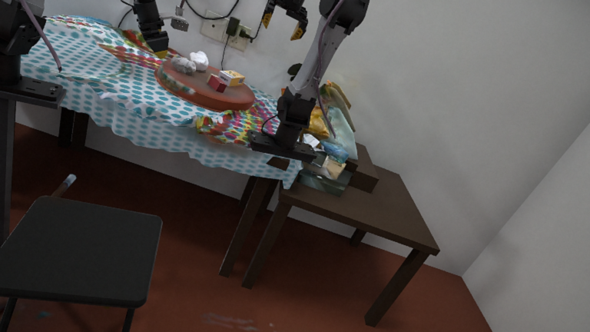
depth reading for point x=144, y=84: 39 in
farther from lens, the beige packaging at x=332, y=169 or point x=318, y=58: The beige packaging at x=332, y=169
camera depth of the yellow medicine box at x=227, y=78: 44 in
point-to-point distance point x=144, y=84–the yellow medicine box at x=227, y=78: 10 in
point x=92, y=84 depth estimate: 34 in
which farther point x=151, y=238 or point x=490, y=263: Point x=490, y=263
farther of point x=519, y=245 and point x=568, y=330: Point x=519, y=245
